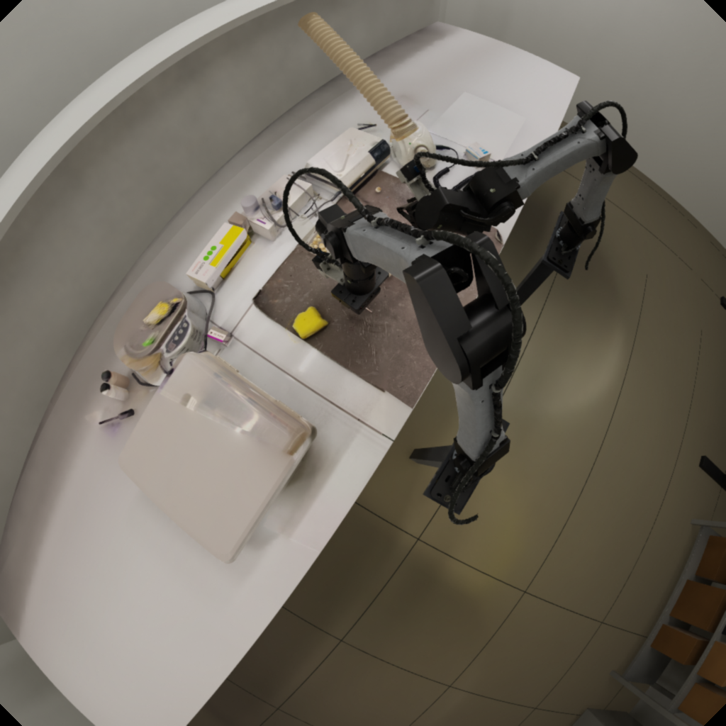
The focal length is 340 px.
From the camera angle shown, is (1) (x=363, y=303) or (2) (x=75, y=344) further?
(2) (x=75, y=344)

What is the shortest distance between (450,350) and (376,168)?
0.729m

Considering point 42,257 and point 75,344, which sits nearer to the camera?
point 42,257

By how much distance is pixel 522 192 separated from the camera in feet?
1.494

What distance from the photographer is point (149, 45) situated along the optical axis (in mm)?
398

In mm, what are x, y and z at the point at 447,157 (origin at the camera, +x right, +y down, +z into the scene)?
(116, -281, 401)

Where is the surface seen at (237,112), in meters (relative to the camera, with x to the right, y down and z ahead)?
(-0.366, -0.729, 0.766)

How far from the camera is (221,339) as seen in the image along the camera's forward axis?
2.227 ft

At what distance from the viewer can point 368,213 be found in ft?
1.309

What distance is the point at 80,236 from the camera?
22.59 inches

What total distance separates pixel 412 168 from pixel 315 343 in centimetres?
39.6

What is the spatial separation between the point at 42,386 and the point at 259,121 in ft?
3.324

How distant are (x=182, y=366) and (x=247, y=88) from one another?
2.676 feet

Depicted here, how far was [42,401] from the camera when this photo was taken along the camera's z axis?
65.5cm

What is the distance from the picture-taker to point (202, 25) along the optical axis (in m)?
0.401

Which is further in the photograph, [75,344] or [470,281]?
[75,344]

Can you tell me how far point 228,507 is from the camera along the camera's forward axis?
50.4 cm

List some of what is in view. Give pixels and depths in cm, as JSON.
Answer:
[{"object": "yellow sponge", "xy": [303, 322], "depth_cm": 69.1}]
